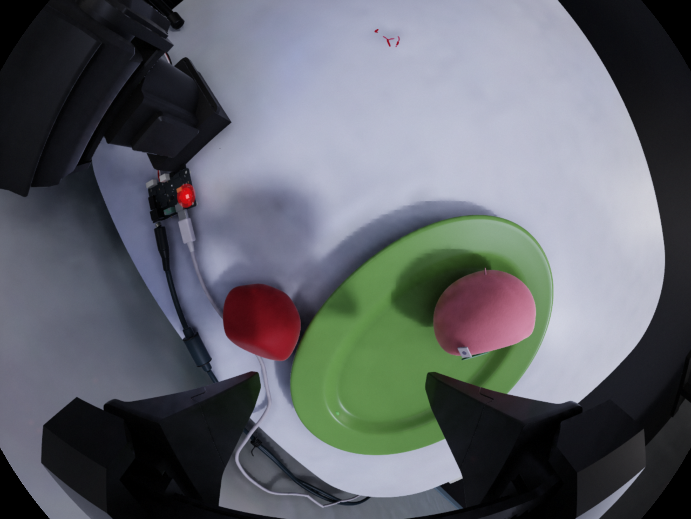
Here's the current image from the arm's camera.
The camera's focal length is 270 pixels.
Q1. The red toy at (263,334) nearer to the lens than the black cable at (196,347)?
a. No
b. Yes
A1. b

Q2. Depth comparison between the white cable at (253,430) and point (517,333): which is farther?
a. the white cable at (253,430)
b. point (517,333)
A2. a

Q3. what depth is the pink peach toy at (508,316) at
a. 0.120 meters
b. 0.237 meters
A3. a

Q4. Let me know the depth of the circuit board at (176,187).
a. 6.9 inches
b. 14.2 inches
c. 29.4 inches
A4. a

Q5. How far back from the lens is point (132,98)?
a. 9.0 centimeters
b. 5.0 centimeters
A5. a

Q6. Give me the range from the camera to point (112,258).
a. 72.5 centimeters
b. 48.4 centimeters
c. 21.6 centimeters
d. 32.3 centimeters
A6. c

